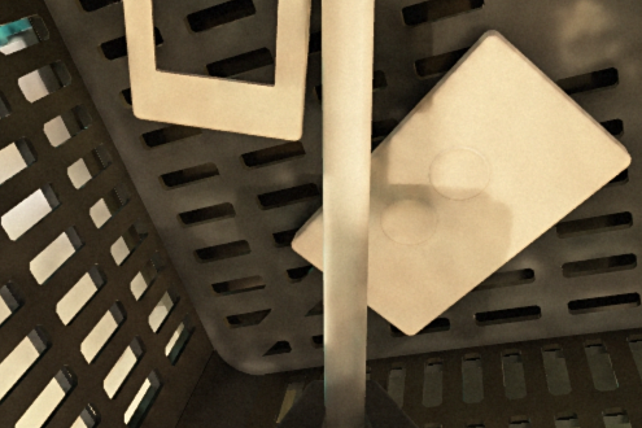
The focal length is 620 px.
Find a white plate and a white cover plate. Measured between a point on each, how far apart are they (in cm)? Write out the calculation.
White plate: at (445, 221), depth ~ 24.8 cm
White cover plate: at (349, 44), depth ~ 7.9 cm
Gap in the image plane ~ 4.8 cm
Depth gap = 24.8 - 7.9 = 16.9 cm
Straight-line distance = sqrt(gap in the image plane**2 + depth gap**2) = sqrt(4.8**2 + 16.9**2) = 17.6 cm
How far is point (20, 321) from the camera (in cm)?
21.0
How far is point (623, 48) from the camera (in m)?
0.223
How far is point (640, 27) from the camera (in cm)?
21.9
